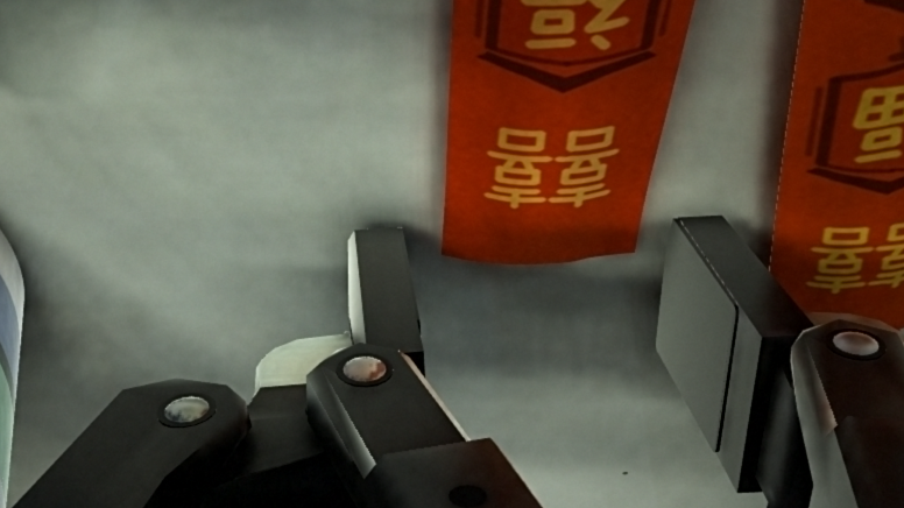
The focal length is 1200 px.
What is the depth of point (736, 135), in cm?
15.3
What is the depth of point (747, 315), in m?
0.139
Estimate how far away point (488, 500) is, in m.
0.096
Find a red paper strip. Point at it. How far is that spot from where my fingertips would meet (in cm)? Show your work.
Where the fingertips would meet: pixel (524, 287), depth: about 17.1 cm
Red paper strip: pixel (549, 57), depth: about 13.6 cm
Ahead = object depth - fingertip depth = 13.6 - 17.1 = -3.5 cm
Right of the fingertips: about -0.2 cm
Down from the fingertips: about -2.3 cm
Distance = sqrt(ahead^2 + right^2 + down^2) = sqrt((-3.5)^2 + (-0.2)^2 + (-2.3)^2) = 4.2 cm
